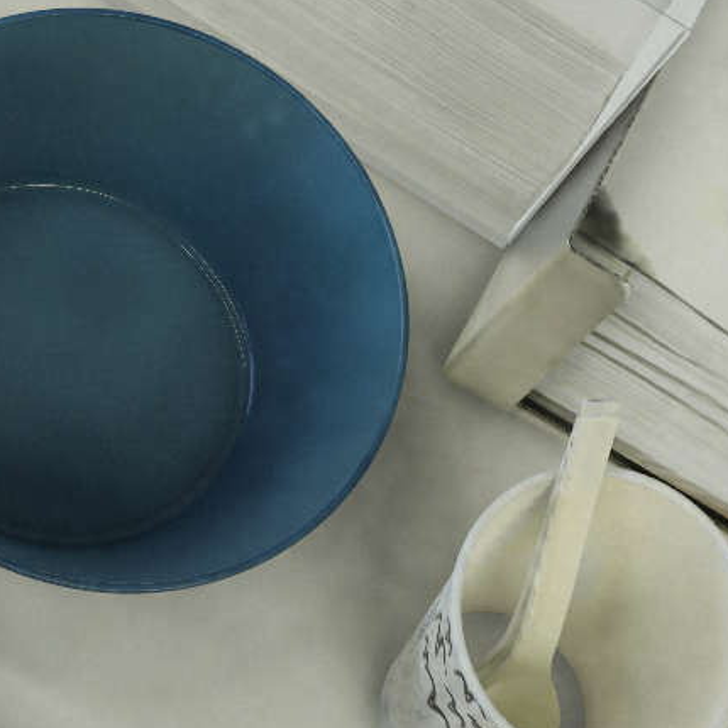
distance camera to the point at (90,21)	117 centimetres
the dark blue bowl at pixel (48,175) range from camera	121 centimetres
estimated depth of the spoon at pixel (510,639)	114 centimetres
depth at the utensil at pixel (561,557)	112 centimetres
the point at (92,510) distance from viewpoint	118 centimetres
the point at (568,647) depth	120 centimetres
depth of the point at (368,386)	117 centimetres
